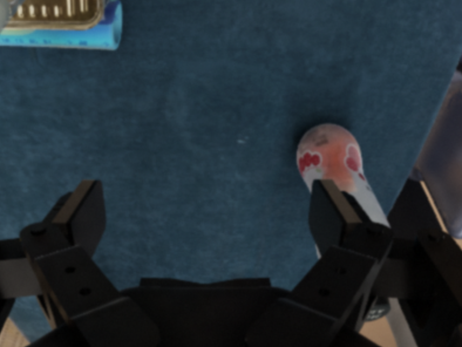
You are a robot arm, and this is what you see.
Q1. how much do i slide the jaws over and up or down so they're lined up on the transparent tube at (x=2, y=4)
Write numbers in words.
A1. Eighty-six millimetres to the left, then eighty millimetres up

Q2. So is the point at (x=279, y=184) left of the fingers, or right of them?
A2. Right

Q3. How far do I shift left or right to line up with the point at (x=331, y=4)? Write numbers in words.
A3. One hundred ten millimetres to the right

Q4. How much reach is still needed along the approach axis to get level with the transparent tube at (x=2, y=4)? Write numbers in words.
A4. Twelve millimetres

